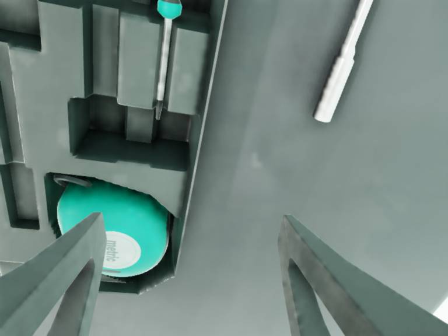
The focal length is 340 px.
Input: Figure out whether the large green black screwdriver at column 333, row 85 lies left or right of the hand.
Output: right
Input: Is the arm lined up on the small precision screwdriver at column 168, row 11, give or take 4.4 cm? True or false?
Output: false
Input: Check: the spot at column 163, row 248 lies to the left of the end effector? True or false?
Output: true
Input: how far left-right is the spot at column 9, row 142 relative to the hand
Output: 8.8 cm left
